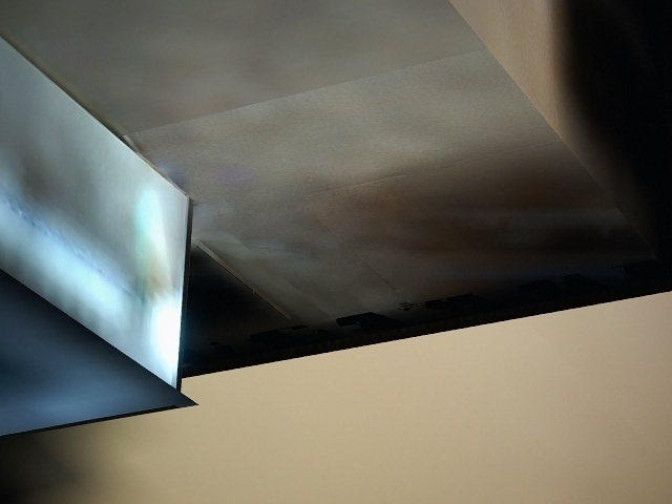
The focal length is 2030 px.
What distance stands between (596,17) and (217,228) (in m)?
0.936

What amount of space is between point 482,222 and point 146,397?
83.1cm

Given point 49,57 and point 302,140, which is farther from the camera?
point 302,140

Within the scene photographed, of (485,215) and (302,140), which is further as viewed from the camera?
(485,215)

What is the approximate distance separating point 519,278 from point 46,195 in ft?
4.106

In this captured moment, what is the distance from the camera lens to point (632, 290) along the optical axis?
4575mm

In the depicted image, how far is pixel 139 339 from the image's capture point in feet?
13.074

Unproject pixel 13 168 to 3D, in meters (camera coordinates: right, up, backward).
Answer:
(-0.587, 0.152, -3.679)

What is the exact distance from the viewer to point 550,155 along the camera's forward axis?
405.3 centimetres

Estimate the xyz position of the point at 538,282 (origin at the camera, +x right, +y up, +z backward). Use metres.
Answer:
(0.457, -0.070, -4.580)

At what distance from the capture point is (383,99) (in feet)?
12.709

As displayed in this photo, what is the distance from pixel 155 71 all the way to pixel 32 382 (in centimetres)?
66.6

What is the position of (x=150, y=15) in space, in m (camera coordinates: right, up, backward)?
(-0.333, 0.425, -3.634)

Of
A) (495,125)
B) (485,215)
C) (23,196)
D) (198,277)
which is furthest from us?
(198,277)

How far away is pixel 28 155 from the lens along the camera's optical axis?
3733 millimetres

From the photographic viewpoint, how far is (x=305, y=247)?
445.1cm

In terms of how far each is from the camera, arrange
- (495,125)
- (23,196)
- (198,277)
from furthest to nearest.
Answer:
(198,277)
(495,125)
(23,196)

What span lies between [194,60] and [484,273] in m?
1.059

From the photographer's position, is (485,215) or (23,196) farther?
(485,215)

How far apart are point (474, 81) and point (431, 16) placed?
23.7 centimetres

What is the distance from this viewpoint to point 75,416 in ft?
13.509

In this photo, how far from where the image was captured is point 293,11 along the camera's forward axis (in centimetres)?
360.9

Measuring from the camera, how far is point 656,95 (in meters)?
4.687
